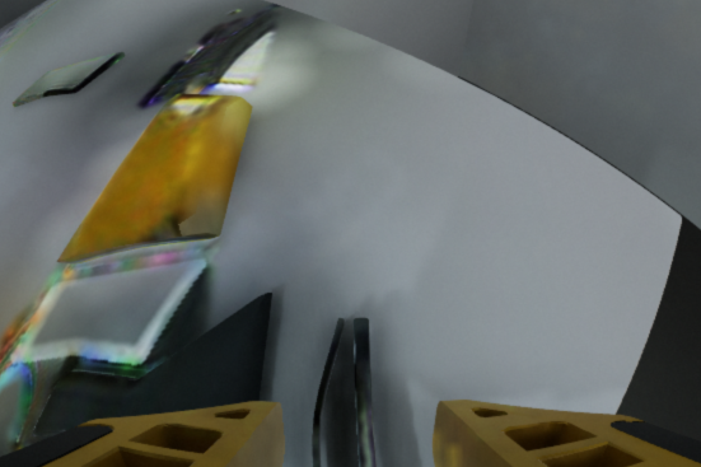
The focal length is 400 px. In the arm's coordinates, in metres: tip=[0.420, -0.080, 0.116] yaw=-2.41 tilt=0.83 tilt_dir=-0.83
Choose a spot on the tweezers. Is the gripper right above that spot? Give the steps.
Tweezers: at (365, 387)
Going straight down, the gripper lands at: (354, 439)
Gap right in the picture ≈ 0.003 m
Gap up in the picture ≈ 0.014 m
Picture right, in the arm's axes = (cos(yaw), sin(yaw)) = (cos(-2.41), sin(-2.41)) = (-0.744, -0.668)
Picture up, in the arm's axes = (-sin(yaw), cos(yaw)) = (0.668, -0.744)
Move = gap right · picture right + gap up · picture up = 0.003 · (-0.744, -0.668) + 0.014 · (0.668, -0.744) = (0.007, -0.012) m
Goal = tip + move = (0.420, -0.080) + (0.007, -0.012) = (0.427, -0.092) m
Length of the move = √(0.007² + (-0.012)²) = 0.014 m
Lined up (within 0.02 m)? 0.014 < 0.02, so yes
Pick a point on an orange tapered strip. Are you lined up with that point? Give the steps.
Orange tapered strip: at (201, 135)
Going straight down, the gripper lands at: (354, 439)
Gap right in the picture ≈ -0.060 m
Gap up in the picture ≈ 0.106 m
Picture right, in the arm's axes = (cos(yaw), sin(yaw)) = (cos(-2.41), sin(-2.41)) = (-0.744, -0.668)
Picture up, in the arm's axes = (-sin(yaw), cos(yaw)) = (0.668, -0.744)
Move = gap right · picture right + gap up · picture up = -0.060 · (-0.744, -0.668) + 0.106 · (0.668, -0.744) = (0.115, -0.039) m
Goal = tip + move = (0.420, -0.080) + (0.115, -0.039) = (0.535, -0.119) m
Length of the move = √(0.115² + (-0.039)²) = 0.121 m
Lined up (within 0.02 m)? 0.121 ≥ 0.02, so no
